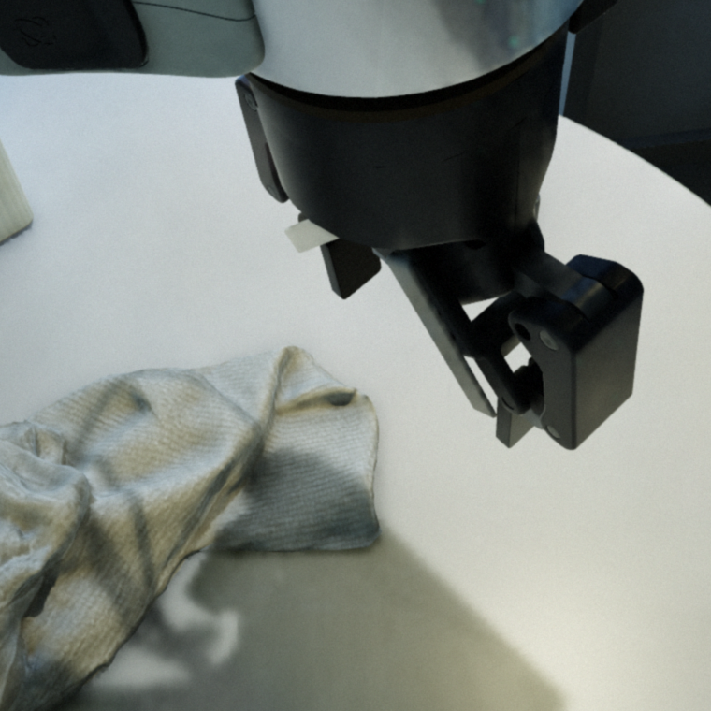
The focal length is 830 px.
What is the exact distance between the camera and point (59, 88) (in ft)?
2.321

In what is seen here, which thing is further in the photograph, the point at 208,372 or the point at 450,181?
the point at 208,372

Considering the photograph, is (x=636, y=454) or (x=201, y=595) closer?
(x=201, y=595)

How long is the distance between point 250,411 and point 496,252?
0.888ft

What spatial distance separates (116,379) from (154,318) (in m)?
0.076

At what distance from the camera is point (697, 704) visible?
0.369 m

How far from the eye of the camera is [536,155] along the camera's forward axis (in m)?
0.197

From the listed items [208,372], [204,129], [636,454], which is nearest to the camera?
[636,454]

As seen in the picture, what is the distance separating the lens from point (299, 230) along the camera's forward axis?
288mm

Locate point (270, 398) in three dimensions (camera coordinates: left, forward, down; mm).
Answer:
(47, 468, 24)

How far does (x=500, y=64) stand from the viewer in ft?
0.503

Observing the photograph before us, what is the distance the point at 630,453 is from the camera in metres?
0.452

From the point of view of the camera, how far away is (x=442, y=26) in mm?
142

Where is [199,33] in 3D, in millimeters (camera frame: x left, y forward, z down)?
(28, 152, -58)

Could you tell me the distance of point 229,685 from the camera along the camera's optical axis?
39.0cm

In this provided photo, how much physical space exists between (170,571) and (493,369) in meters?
0.242

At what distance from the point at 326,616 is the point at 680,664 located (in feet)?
0.552

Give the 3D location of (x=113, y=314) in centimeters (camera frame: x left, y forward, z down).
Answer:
(15.6, 54.3, -2.6)

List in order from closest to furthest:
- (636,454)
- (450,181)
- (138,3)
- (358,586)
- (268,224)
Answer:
(138,3) < (450,181) < (358,586) < (636,454) < (268,224)

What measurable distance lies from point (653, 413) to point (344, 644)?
21.5 cm

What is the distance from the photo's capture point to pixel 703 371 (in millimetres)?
482

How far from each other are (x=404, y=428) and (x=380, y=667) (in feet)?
0.445

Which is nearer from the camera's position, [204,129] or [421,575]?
[421,575]
